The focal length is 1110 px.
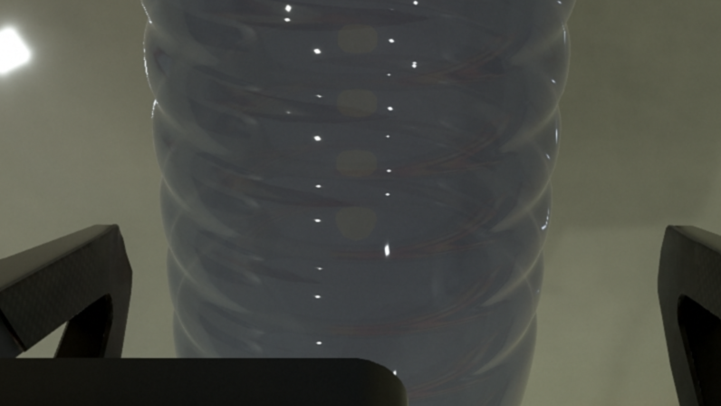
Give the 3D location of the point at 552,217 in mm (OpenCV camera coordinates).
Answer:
(47, 3, 274)

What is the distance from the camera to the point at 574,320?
291 millimetres

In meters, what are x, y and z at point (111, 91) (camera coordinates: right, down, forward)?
(-0.057, -0.025, 0.256)

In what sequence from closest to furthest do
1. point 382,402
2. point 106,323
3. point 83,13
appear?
1. point 382,402
2. point 106,323
3. point 83,13

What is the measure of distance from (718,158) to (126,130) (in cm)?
14.0

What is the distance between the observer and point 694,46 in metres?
0.250

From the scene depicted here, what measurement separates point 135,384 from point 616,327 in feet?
0.665

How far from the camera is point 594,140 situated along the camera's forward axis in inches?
10.33

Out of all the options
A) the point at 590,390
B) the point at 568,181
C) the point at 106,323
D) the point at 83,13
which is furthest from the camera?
the point at 590,390

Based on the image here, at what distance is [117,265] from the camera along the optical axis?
7.42 inches

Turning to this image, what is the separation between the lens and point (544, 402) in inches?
12.06

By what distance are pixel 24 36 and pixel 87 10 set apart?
16 millimetres

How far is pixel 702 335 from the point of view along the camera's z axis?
0.180 metres

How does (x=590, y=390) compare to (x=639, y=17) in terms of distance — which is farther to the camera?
(x=590, y=390)

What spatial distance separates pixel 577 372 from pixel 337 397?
0.203 meters

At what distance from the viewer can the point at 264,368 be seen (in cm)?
11.3

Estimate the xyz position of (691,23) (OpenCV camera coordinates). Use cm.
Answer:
(7.4, -4.0, 24.7)

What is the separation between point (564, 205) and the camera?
0.892 feet

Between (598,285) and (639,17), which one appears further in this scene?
(598,285)

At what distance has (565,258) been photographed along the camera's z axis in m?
0.281

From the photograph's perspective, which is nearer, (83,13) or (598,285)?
(83,13)

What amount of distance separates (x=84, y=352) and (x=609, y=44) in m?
0.136
